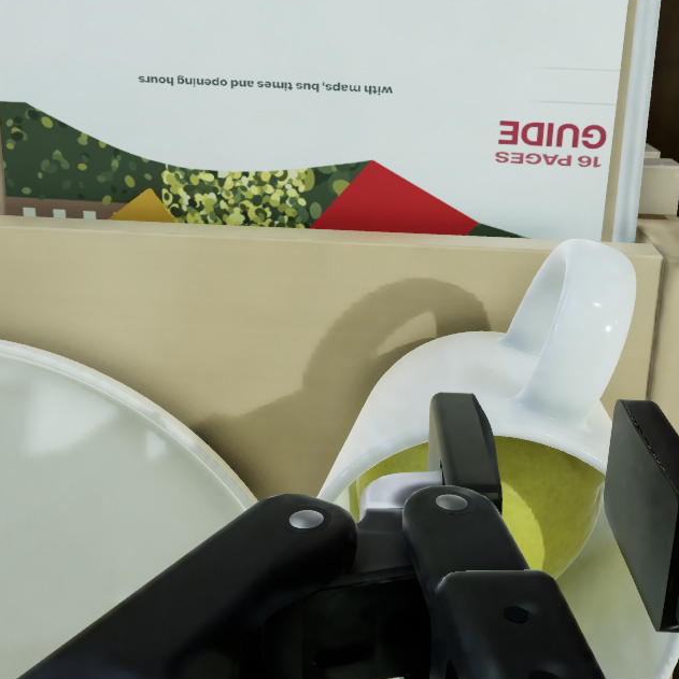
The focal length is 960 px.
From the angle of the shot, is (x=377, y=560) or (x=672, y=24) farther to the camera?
(x=672, y=24)

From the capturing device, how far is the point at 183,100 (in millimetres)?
329

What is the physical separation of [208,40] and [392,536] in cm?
23.9

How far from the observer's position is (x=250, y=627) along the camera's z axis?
10.1 centimetres

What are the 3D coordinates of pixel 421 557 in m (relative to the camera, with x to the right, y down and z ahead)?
(0.009, 0.025, 0.110)

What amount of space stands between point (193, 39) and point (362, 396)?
0.437 feet

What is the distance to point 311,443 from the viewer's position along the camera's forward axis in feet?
1.088

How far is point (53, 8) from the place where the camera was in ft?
1.064

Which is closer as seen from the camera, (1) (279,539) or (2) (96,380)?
(1) (279,539)

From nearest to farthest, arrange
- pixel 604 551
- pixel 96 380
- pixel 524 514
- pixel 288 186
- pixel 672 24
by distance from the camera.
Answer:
pixel 524 514
pixel 604 551
pixel 96 380
pixel 288 186
pixel 672 24

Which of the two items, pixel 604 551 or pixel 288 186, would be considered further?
pixel 288 186

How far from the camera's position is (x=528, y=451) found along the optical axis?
255 millimetres

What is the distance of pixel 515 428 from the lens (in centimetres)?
21.2

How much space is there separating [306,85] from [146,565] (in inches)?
7.03

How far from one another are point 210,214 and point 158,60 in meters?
0.056

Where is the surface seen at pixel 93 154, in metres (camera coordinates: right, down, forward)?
(-0.088, -0.066, 0.341)

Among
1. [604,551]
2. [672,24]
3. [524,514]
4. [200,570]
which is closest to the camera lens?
[200,570]

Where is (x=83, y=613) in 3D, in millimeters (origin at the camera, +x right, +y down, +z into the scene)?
(-95, 101, 358)

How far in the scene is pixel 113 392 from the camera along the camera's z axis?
1.023 ft

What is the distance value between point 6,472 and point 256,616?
0.872 ft

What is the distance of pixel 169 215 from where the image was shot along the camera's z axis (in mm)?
341

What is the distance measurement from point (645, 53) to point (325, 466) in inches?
6.88

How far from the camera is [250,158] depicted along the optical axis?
0.334 meters
